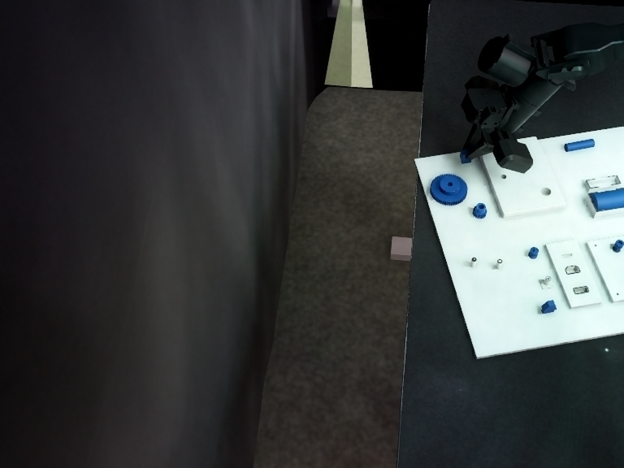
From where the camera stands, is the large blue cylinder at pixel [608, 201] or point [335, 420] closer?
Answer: large blue cylinder at pixel [608, 201]
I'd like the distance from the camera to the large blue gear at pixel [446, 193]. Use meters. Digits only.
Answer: 1.26
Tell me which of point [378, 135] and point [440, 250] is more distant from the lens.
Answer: point [378, 135]
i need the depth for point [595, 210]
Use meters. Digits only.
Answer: 1.22
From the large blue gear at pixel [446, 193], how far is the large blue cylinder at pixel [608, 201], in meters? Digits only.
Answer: 0.26
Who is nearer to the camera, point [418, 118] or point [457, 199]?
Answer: point [457, 199]
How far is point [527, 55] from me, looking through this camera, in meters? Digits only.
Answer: 1.12
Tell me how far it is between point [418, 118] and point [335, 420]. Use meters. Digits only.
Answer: 1.09
